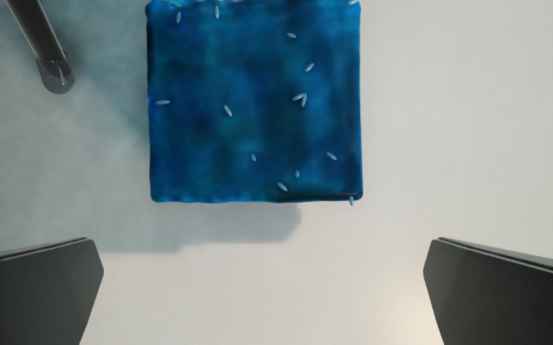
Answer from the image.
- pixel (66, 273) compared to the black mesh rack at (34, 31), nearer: Pixel (66, 273)
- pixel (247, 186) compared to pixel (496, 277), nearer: Pixel (496, 277)
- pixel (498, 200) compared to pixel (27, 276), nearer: Pixel (27, 276)
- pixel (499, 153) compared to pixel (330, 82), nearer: Pixel (330, 82)
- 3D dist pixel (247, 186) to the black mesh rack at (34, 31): 0.09m
